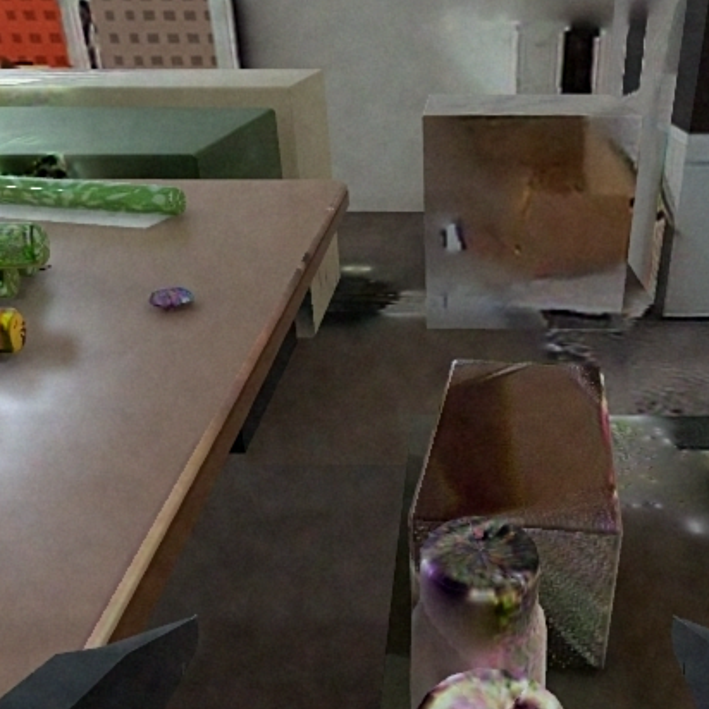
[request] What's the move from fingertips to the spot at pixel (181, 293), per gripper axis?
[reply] Measured from the fingertips in the gripper frame, the spot at pixel (181, 293) lies 17.9 cm to the left, 8.4 cm up and 33.3 cm forward.
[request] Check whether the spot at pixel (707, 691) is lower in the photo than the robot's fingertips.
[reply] Yes.
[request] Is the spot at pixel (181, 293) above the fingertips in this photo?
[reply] Yes.
